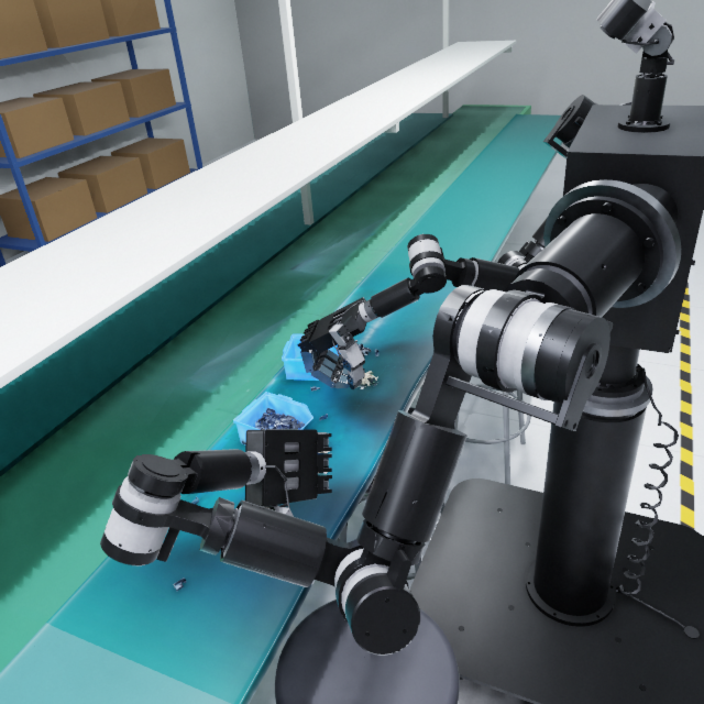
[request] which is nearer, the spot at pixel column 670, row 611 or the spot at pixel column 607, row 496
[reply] The spot at pixel column 607, row 496.
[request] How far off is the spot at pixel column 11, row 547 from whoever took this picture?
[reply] 1.22 m.
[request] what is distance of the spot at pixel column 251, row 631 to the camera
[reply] 1.02 m.
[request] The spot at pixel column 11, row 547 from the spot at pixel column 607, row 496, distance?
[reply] 1.13 m.
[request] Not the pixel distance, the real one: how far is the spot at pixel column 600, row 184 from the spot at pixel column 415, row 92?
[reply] 2.02 m.
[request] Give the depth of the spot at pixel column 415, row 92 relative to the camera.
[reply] 2.57 m.
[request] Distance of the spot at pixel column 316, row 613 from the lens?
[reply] 1.25 m.
